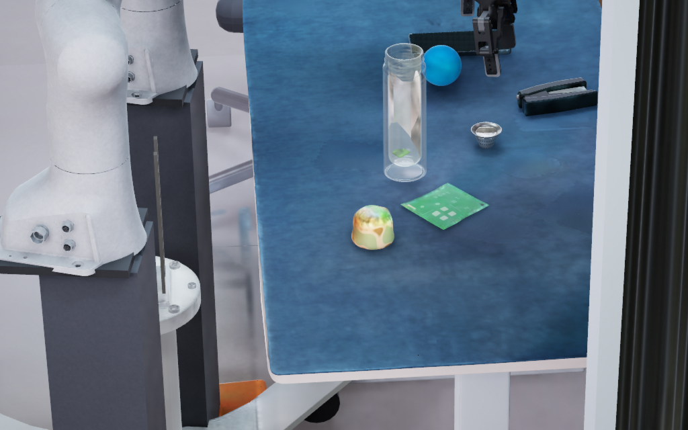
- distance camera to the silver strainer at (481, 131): 3.96 metres
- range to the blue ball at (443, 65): 4.09 metres
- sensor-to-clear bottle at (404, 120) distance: 3.83 metres
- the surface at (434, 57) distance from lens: 4.10 metres
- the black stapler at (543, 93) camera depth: 4.06 metres
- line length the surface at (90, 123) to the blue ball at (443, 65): 0.72 metres
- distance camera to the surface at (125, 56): 3.49 metres
